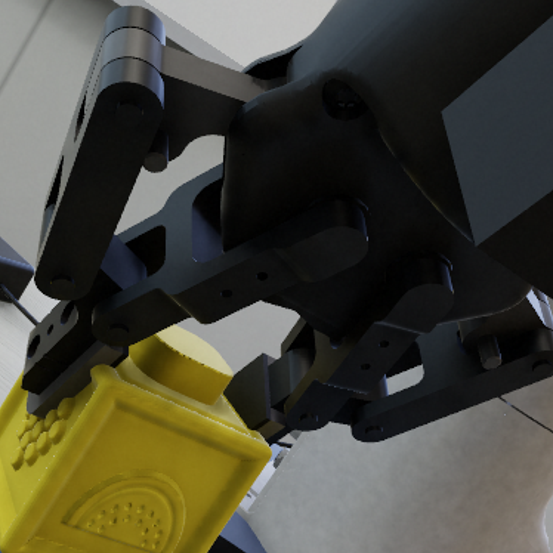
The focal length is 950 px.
Depth-wise, the yellow block near 166,414 or the spot at pixel 82,40: which comes first?
yellow block near 166,414
Would the spot at pixel 442,521 be farther from the viewpoint than the spot at pixel 105,119? Return a boolean.
True
I'm checking: the spot at pixel 79,181 further than 3.7 inches from the camera? Return a boolean.
True
Is the separation between the spot at pixel 516,549 and the camera under 50 inches? Return a boolean.
True
I wonder if the spot at pixel 429,469 is further away from the camera than the spot at pixel 389,83. Return a boolean.
True
